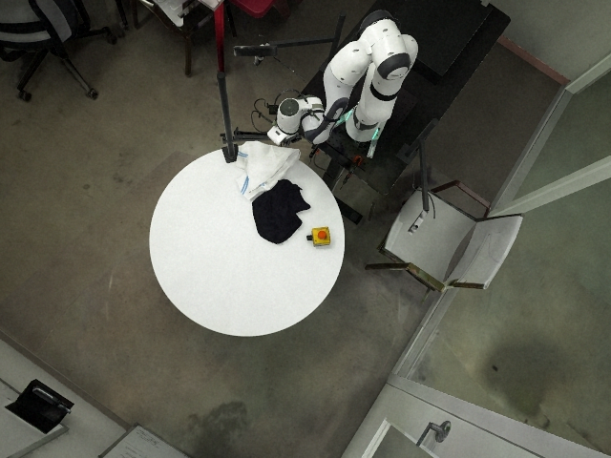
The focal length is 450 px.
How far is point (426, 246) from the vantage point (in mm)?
2499

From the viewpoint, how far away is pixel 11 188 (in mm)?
2732

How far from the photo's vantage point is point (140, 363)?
2.607 metres

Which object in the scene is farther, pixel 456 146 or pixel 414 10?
pixel 456 146

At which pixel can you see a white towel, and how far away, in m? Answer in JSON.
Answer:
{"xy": [258, 170], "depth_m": 2.147}

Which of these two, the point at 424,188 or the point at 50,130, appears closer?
the point at 424,188

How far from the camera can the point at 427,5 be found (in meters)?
2.182

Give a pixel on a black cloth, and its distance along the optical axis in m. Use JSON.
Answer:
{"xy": [270, 205], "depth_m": 2.119}

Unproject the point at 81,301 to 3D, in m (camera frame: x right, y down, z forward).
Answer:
(-1.304, 0.420, 2.643)

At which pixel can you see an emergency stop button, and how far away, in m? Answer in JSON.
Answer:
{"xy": [318, 236], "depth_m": 2.040}

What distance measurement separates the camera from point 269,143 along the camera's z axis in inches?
116.01

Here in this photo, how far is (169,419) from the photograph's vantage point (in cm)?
256.3

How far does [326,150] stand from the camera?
2.077 metres

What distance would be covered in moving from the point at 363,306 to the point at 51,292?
1.845 metres

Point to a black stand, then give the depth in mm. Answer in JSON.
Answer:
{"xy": [230, 148], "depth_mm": 2057}

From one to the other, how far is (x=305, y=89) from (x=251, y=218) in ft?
2.154

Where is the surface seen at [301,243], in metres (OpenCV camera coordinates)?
(-0.020, 0.069, 2.118)

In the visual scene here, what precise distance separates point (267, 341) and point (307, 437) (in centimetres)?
59.2

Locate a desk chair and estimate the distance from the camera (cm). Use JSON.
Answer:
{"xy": [45, 24], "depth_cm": 236.5}

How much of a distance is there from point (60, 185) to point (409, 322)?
229.3cm

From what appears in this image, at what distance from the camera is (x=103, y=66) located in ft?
9.651

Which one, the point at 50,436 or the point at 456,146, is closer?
the point at 50,436
